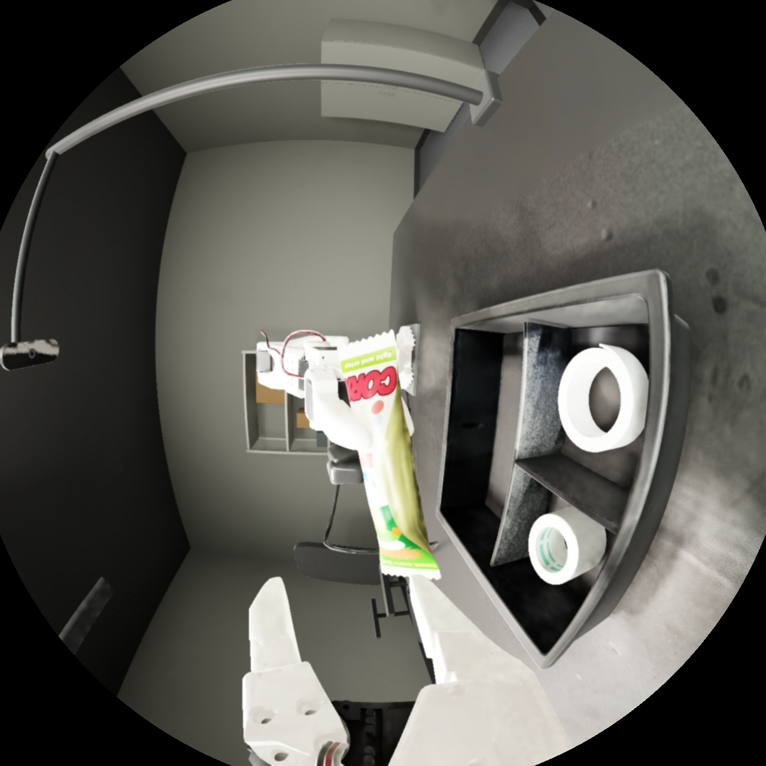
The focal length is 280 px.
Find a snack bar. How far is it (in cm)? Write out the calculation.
Position in the image: (399, 522)
Edge pixels: (360, 465), (412, 455)
Size in pixels = sqrt((412 - 360)**2 + (465 - 455)**2) = 53 px
Real size ~ 3.0 cm
Distance = focal length * real size / size in pixels = 280 * 3.0 / 53 = 15.8 cm
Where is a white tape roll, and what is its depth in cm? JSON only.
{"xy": [577, 419], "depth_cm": 11.8}
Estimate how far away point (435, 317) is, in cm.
38.0
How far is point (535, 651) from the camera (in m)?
0.077
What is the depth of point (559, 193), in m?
0.132
